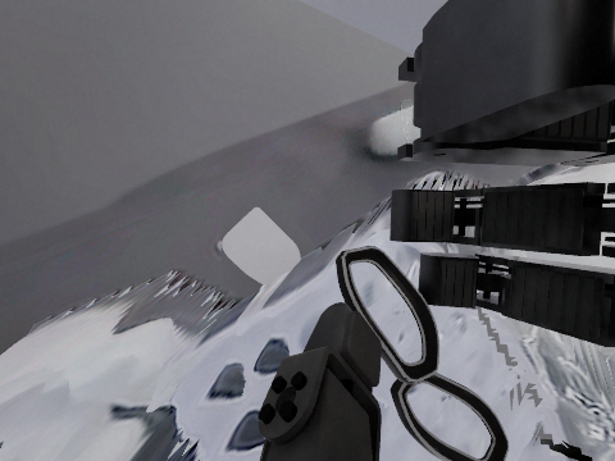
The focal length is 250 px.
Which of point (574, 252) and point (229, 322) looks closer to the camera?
point (574, 252)

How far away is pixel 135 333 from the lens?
0.399 ft

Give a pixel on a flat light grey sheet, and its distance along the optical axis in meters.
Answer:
(272, 251), 0.157 meters

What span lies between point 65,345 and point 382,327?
14.0cm

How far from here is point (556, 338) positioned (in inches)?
4.69

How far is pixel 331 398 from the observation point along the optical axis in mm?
63

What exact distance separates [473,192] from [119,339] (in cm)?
17.2

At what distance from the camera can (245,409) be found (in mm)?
115

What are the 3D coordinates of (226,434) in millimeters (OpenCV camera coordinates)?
(-33, 87, 110)

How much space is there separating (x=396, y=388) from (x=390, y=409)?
1.4cm

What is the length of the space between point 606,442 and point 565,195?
14.5 cm

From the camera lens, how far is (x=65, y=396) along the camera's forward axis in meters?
0.12

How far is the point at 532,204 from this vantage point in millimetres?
83

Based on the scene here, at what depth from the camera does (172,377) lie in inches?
4.71

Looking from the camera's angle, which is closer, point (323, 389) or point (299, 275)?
point (323, 389)

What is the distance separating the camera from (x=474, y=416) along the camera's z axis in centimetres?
11.9

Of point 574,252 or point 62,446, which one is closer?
point 574,252

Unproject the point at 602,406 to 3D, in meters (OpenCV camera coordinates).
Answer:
(0.152, 0.090, 0.113)
